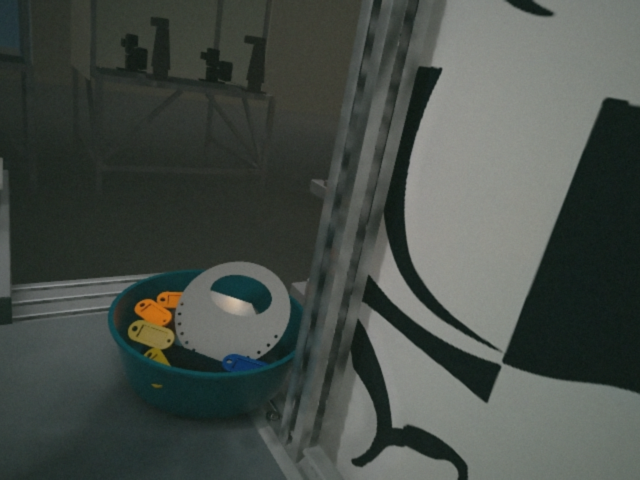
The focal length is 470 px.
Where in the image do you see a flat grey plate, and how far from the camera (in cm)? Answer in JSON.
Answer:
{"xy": [241, 332], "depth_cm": 41.7}

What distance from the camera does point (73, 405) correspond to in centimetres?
36.4

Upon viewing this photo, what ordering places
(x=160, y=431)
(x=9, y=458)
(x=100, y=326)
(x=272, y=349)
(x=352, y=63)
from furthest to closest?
(x=100, y=326)
(x=272, y=349)
(x=160, y=431)
(x=9, y=458)
(x=352, y=63)

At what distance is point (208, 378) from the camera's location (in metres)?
0.34

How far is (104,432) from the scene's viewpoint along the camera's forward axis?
346mm

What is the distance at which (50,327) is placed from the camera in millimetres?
449

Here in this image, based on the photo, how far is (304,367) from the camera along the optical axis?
0.37m

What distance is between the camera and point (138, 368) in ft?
1.17

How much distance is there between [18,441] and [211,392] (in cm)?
13.6

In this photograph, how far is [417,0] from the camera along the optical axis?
0.27 meters

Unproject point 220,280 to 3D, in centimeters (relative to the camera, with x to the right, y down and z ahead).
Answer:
(-10.7, 4.3, 50.0)

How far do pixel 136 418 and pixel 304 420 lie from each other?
132 millimetres

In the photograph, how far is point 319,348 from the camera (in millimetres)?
338

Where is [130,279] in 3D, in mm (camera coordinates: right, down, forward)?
(-234, 49, 574)

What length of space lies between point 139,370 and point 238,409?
0.08m

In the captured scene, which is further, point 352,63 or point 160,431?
point 160,431

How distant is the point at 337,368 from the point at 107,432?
0.18 meters

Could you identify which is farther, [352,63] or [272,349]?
[272,349]
